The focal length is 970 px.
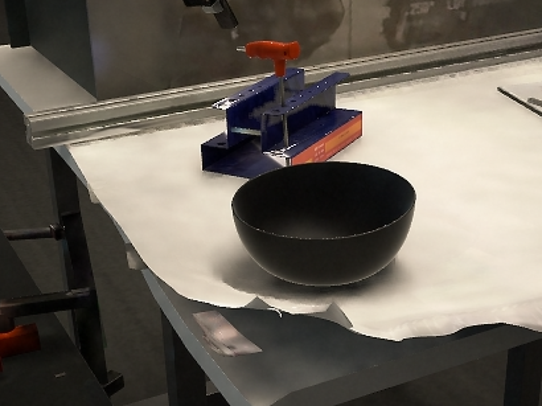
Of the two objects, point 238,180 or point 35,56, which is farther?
point 35,56

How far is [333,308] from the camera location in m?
0.689

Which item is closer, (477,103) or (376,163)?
(376,163)

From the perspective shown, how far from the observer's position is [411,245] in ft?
3.100

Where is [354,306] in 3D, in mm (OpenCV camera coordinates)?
(70, 86, 803)

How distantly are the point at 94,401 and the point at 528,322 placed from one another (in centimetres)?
34.2

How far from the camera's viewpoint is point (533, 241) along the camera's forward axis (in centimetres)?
94.0

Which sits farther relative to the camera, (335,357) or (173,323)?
(173,323)

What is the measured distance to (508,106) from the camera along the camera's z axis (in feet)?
4.390

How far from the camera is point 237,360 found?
765 mm

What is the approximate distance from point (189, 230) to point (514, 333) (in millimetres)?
349

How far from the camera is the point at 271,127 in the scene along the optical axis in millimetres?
1109

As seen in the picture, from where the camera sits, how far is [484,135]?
1.232 meters

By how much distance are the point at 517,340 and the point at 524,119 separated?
53.7 cm

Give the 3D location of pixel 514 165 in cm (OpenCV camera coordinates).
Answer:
(28.5, -4.3, 113.0)

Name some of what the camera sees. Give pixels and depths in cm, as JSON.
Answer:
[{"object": "black bowl", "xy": [350, 238], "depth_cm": 81.6}]

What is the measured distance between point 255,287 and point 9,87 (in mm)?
832

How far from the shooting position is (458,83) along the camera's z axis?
1450mm
